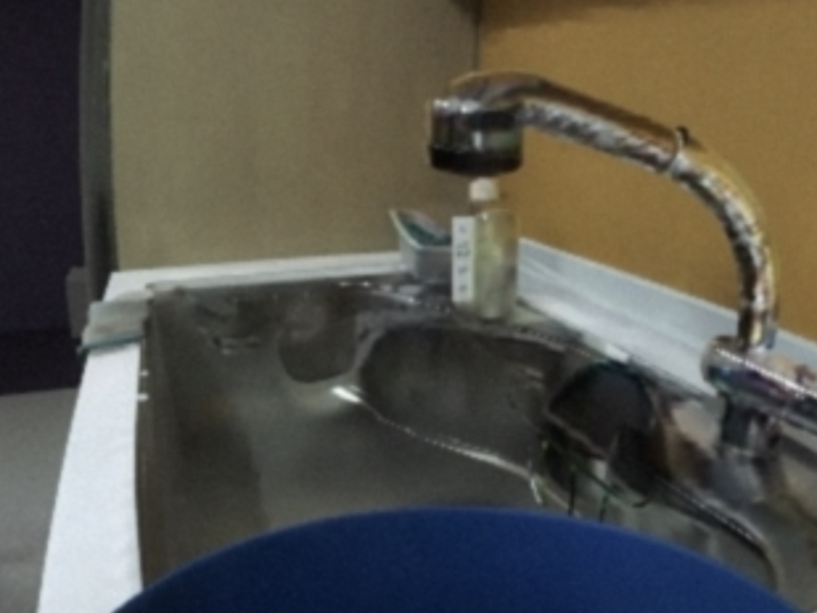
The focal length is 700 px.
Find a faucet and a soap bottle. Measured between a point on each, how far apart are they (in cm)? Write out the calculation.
Faucet: at (508, 99), depth ≈ 38.5 cm
Soap bottle: at (474, 276), depth ≈ 82.6 cm
Gap across the image ≈ 5.7 cm
Depth gap = 82.6 - 38.5 = 44.1 cm
Distance = √(gap across the image² + depth gap²) = √(5.7² + 44.1²) = 44.5 cm
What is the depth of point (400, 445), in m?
0.943
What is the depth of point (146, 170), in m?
0.974
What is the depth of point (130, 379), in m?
0.574
